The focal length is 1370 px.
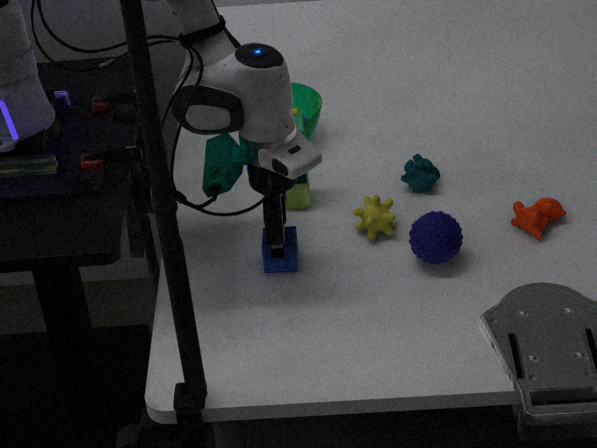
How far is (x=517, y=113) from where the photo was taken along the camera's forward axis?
2.517 m

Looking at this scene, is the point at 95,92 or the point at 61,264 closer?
the point at 61,264

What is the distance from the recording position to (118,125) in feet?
7.852

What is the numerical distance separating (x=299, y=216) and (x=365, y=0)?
76.3 centimetres

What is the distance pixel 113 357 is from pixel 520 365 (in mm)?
1161

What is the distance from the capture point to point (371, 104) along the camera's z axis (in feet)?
8.458

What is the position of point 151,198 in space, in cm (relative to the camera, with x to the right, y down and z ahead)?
(-24.7, -4.3, 230.6)

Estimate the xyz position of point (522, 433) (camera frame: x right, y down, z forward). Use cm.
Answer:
(31.9, 29.8, 194.0)

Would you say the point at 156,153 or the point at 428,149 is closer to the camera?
the point at 156,153

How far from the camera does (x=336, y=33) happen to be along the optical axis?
280.3cm

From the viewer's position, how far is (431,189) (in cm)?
235.0

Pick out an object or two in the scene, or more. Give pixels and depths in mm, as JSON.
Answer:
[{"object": "orange toy", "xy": [536, 222], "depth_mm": 2200}, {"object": "purple ball", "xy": [426, 232], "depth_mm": 2136}, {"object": "yellow spiky toy", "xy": [380, 217], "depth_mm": 2227}]

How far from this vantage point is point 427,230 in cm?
213.7

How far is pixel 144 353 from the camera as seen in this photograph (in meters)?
2.877

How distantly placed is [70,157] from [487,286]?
2.398ft

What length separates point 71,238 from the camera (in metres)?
2.143

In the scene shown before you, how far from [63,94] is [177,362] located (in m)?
0.622
